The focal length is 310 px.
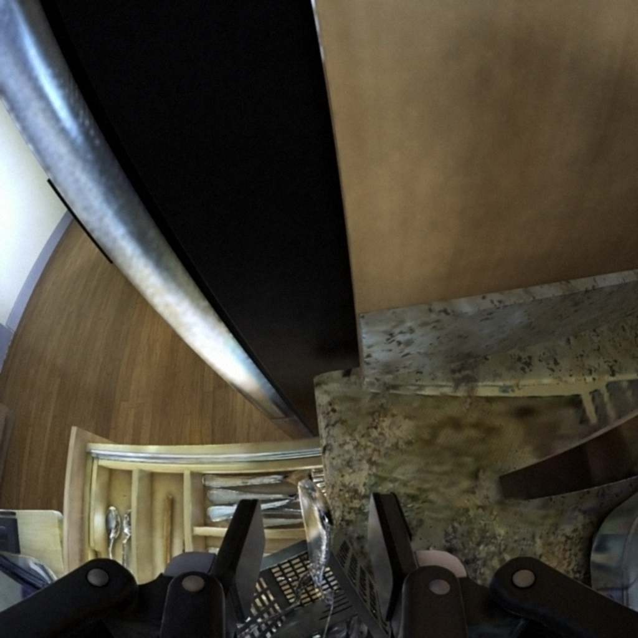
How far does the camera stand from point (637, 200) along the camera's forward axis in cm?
14.8

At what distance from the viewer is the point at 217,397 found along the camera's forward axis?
4.386 ft

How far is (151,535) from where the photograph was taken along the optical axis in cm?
34.9

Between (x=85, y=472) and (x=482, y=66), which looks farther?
(x=85, y=472)

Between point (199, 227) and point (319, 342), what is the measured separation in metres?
0.179

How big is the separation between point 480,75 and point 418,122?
0.040 m

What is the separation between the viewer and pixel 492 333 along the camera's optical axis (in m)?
0.271

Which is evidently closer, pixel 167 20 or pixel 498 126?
pixel 167 20

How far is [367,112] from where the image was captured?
11.8 centimetres

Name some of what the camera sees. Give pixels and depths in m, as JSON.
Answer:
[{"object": "fridge door", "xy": [108, 219], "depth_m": 0.168}, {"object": "silver utensil", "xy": [311, 501], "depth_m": 0.080}, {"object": "dark brown board", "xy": [544, 476], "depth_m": 0.163}]

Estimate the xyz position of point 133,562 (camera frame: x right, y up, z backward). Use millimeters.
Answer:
(-266, -348, -297)

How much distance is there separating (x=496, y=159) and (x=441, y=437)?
25.1cm

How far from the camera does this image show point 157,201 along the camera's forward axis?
6.51 inches

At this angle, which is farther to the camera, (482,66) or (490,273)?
(490,273)

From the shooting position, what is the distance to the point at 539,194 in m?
0.155

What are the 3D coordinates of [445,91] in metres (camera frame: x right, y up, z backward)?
(0.057, 0.102, -0.108)

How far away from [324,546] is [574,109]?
0.776 feet

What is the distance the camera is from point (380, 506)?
79mm
